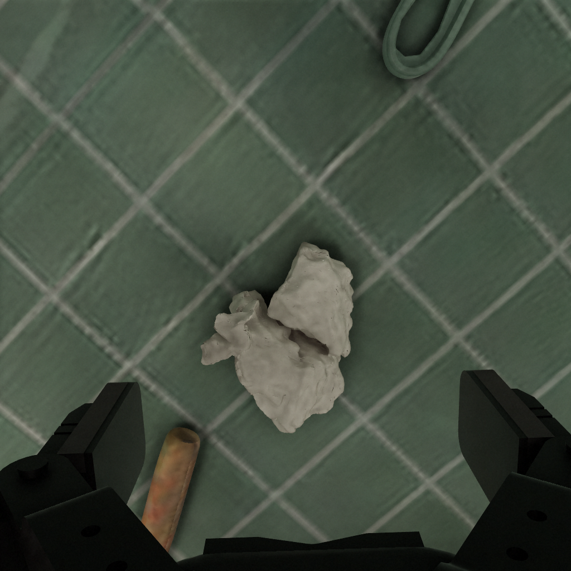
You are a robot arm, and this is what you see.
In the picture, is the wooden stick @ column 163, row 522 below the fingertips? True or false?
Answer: true
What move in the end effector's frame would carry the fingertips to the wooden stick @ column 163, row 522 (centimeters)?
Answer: 4.9 left, 7.5 down, 6.0 forward
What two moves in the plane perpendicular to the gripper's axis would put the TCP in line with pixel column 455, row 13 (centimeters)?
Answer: 5.1 right, 10.4 up
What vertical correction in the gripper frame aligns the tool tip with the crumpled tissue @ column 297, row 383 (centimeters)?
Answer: 1.1 down
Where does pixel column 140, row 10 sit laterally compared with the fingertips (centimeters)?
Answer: 5.1 left
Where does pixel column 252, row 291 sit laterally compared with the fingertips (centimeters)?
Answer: 1.5 left
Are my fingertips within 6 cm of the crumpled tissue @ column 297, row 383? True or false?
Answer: true
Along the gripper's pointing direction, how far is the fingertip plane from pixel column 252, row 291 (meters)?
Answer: 0.068
